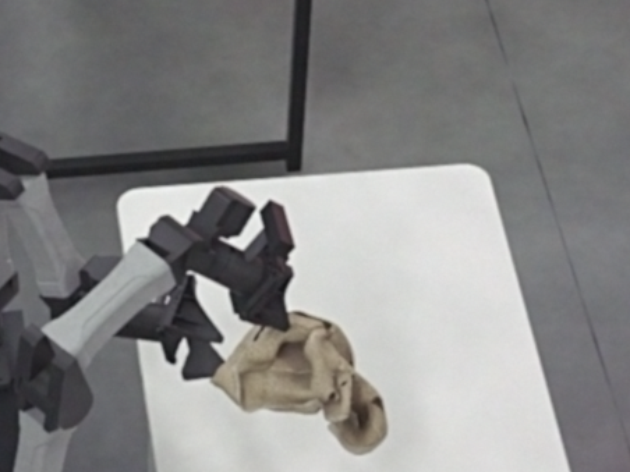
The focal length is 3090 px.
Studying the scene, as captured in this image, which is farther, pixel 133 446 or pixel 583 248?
pixel 583 248

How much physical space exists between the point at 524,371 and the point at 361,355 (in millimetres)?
247

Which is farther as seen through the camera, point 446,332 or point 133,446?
point 133,446

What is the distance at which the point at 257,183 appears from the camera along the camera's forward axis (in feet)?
16.198

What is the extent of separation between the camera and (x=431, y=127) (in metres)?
6.225

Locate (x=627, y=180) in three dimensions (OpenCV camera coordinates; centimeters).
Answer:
(62.1, -11.1, 614.2)

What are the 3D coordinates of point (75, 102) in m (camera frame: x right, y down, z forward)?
(-0.482, -0.270, 6.226)

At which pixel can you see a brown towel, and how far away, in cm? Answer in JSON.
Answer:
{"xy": [354, 414], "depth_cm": 435.5}

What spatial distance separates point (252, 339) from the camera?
14.257 feet

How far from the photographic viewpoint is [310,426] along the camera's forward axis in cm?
457.0

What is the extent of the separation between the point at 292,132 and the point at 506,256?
1262 millimetres

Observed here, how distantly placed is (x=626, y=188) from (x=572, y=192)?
4.34 inches

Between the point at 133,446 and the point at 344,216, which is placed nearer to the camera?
the point at 344,216

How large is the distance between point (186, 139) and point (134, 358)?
1.989 feet

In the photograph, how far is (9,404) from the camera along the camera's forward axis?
4657 millimetres

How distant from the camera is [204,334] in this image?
4328mm

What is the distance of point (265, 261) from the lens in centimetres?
419.9

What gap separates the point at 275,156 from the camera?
6.069m
